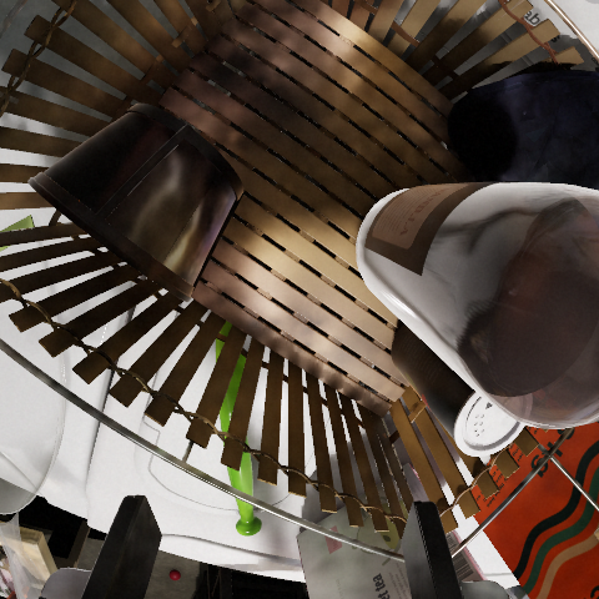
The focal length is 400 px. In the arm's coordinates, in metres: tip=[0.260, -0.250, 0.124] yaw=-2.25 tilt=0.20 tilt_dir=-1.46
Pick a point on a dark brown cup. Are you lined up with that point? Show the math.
Dark brown cup: at (174, 215)
Going straight down, the gripper lands at: (260, 349)
Error right in the image ≈ -0.032 m
Error up in the image ≈ 0.080 m
Image right, in the arm's axes = (cos(yaw), sin(yaw)) = (cos(-2.25), sin(-2.25)) = (-0.628, -0.778)
Image up, in the arm's axes = (-sin(yaw), cos(yaw)) = (0.778, -0.628)
Move = error right × image right + error up × image up = -0.032 × (-0.628, -0.778) + 0.080 × (0.778, -0.628) = (0.082, -0.025) m
Goal = tip + move = (0.260, -0.250) + (0.082, -0.025) = (0.342, -0.275) m
Distance to move = √(0.082² + (-0.025)²) = 0.086 m
Lined up (within 0.02 m)? 0.086 ≥ 0.02, so no
